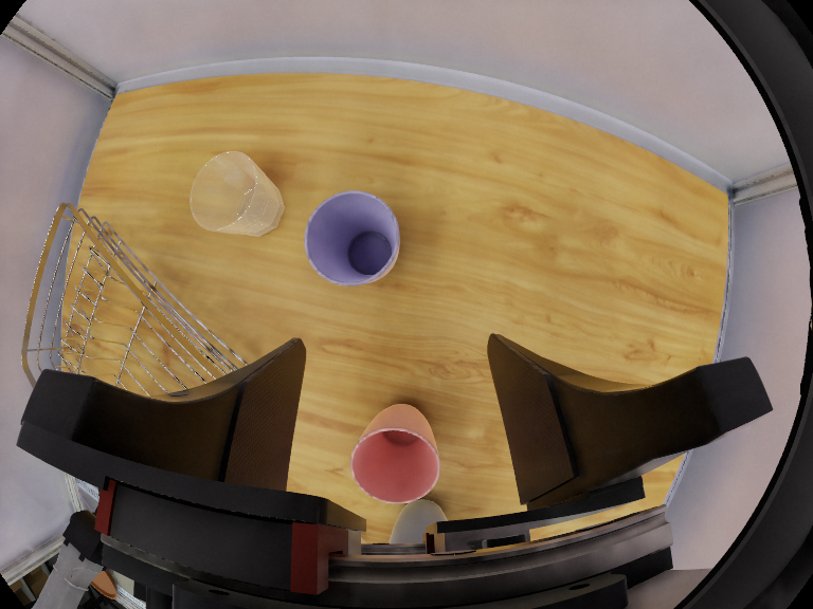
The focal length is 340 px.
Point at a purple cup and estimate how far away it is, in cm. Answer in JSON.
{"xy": [347, 239], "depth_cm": 35.5}
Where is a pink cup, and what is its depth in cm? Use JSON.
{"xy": [405, 458], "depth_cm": 34.2}
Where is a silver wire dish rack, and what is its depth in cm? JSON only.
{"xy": [212, 369], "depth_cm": 27.0}
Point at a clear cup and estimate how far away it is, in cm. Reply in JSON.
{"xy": [250, 191], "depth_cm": 36.4}
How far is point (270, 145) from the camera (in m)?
0.37
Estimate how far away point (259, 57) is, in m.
0.38
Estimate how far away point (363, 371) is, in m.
0.37
